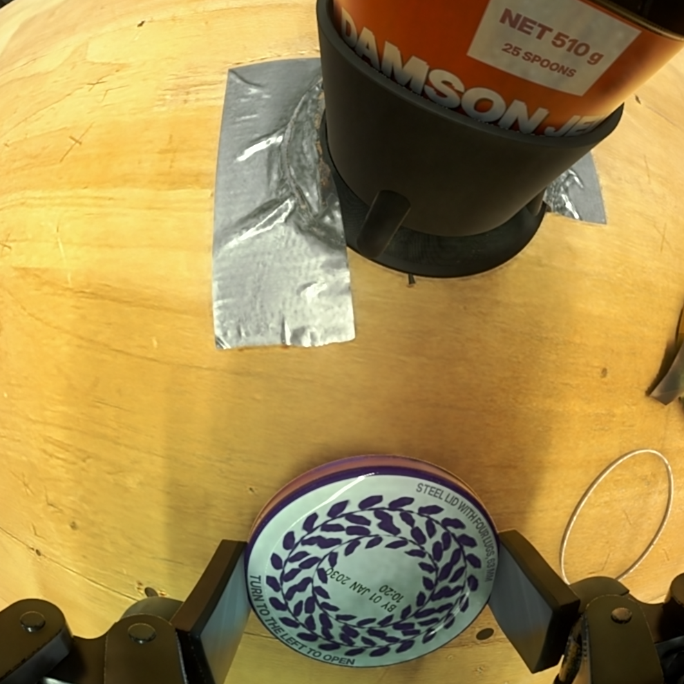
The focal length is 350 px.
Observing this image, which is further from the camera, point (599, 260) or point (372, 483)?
point (599, 260)

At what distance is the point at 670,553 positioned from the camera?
12.0 cm

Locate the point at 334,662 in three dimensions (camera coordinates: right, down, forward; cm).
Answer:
(-0.2, 8.9, 7.0)

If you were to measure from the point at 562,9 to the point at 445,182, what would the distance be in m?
0.052

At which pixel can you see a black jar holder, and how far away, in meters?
[471,215], 0.092 meters

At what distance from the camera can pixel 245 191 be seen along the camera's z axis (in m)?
0.120

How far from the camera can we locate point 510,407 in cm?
12.0

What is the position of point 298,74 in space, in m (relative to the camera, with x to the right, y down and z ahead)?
(-0.018, -0.114, 0.121)

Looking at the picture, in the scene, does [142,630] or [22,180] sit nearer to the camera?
[142,630]

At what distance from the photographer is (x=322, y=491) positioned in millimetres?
72

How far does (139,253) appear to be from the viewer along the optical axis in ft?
0.394

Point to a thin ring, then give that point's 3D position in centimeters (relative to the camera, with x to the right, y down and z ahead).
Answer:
[582, 500], at (10.4, 6.8, 11.8)

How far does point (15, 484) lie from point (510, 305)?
0.820ft

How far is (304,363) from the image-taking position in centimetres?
12.0

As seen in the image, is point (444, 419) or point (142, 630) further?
point (444, 419)

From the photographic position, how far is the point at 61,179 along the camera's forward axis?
12.0 cm

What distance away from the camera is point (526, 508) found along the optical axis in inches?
4.73

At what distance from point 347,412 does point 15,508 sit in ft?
0.627

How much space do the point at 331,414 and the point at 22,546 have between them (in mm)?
201
